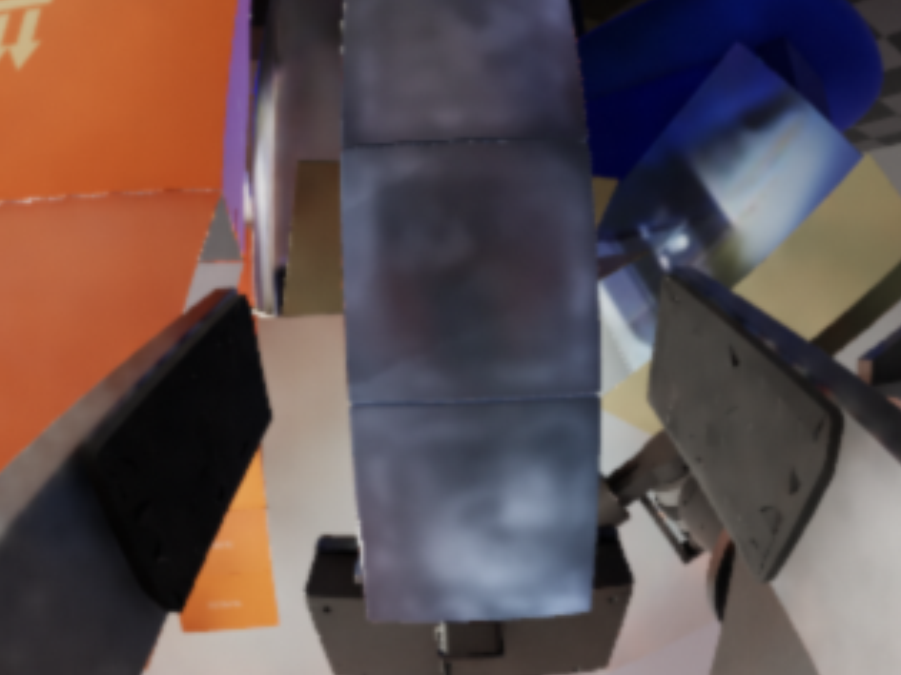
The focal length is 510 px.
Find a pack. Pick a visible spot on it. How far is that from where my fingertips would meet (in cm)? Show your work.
Where the fingertips would meet: at (459, 351), depth ~ 8.1 cm
Pack: at (507, 519), depth ~ 8.3 cm
Ahead = object depth - fingertip depth = 8.3 - 8.1 = 0.2 cm
Right of the fingertips ~ 0.9 cm
Down from the fingertips ~ 3.0 cm
Straight-line distance = sqrt(ahead**2 + right**2 + down**2) = sqrt(0.2**2 + 0.9**2 + 3.0**2) = 3.1 cm
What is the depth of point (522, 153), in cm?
8.3
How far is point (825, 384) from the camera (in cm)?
4.0
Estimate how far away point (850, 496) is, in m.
0.03
